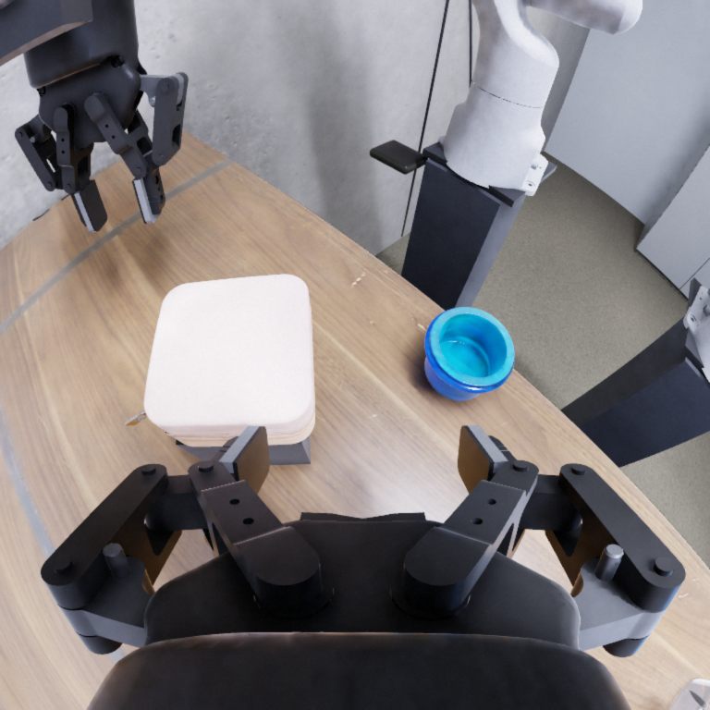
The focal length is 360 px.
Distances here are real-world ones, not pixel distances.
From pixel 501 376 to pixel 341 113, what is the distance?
881 mm

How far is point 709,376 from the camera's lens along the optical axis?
33.3cm

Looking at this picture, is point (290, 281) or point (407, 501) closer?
point (290, 281)

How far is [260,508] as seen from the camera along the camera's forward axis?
0.243 feet

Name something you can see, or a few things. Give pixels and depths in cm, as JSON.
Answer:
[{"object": "blue bowl", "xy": [456, 372], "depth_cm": 27.4}, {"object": "pink square box", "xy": [250, 362], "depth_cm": 18.9}]

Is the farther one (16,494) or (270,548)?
(16,494)

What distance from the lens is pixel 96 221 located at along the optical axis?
8.31 inches

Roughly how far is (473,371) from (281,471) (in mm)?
197

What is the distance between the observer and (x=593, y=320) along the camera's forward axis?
4.796 ft

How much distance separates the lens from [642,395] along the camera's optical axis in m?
0.455

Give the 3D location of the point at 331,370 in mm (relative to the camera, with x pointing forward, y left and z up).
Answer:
(328, 22, -14)

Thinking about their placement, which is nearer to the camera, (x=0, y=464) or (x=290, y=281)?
(x=290, y=281)

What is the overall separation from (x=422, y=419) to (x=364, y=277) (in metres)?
0.164

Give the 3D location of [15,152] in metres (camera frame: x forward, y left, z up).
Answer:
(0.329, 0.560, 0.335)

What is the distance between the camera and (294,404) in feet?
0.589

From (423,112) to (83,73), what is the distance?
3.964 ft

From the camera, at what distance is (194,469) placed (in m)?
0.100

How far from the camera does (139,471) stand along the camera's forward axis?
0.094 m
